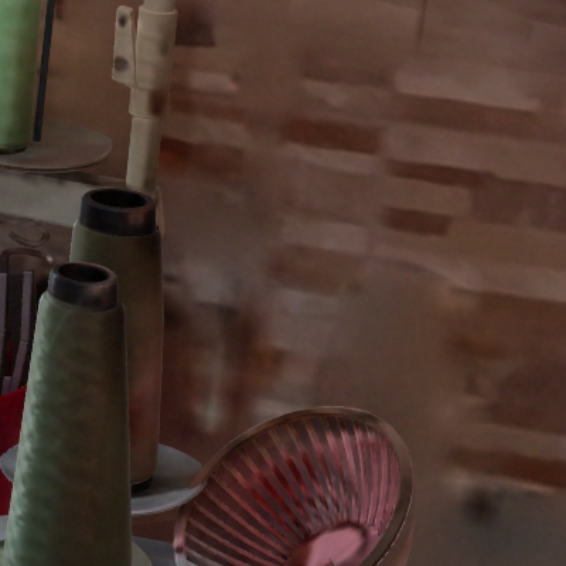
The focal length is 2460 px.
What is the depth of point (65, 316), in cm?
127.2
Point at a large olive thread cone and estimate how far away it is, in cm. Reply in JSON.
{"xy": [81, 429], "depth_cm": 127.9}
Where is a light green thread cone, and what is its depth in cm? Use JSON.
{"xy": [4, 68], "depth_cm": 147.7}
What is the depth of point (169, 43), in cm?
146.3
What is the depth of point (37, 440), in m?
1.29
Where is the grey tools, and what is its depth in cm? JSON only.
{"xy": [7, 381], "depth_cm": 149.8}
